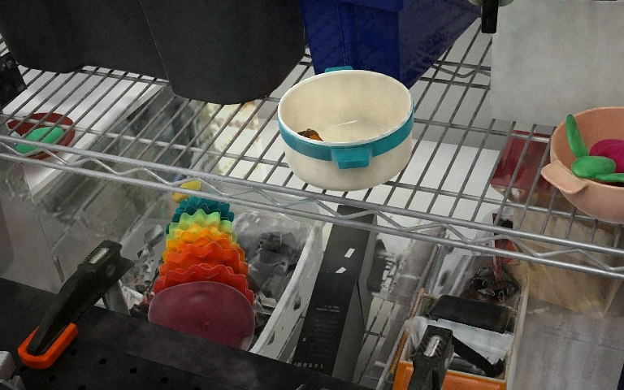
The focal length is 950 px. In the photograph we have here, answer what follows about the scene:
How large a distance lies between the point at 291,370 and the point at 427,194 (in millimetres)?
1401

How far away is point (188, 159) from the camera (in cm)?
165.3

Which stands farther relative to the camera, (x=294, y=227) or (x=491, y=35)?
(x=491, y=35)

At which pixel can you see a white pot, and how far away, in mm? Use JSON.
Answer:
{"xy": [361, 119], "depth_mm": 943}

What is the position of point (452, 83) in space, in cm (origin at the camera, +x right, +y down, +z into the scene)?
(15.5, -12.3, 104.5)

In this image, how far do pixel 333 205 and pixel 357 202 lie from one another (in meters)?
1.179

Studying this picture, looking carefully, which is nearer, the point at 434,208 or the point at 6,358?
the point at 6,358

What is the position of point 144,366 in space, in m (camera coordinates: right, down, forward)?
(-0.116, 0.119, 0.655)

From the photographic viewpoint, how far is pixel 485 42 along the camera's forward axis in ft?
6.453

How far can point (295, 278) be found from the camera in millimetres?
1447

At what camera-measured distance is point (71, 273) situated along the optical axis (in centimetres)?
145.0

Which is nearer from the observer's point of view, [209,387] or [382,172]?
[209,387]

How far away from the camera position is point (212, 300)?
1280 millimetres

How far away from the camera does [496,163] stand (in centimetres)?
87.7

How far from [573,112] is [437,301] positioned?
1.297ft

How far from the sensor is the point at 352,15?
36.18 inches

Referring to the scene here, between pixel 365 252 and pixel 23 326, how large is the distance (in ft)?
2.752

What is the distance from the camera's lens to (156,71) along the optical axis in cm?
103.5
